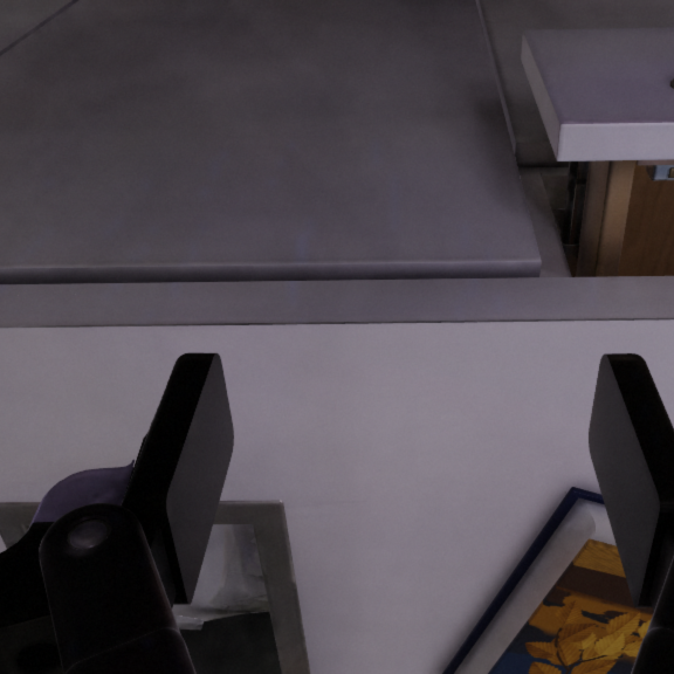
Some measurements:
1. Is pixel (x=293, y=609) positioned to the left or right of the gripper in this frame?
left
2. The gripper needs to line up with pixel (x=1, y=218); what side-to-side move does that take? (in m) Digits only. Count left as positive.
+0.235
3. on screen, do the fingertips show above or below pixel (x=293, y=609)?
above
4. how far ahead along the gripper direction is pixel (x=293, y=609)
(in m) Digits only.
0.198
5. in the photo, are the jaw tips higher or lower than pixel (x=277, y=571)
higher
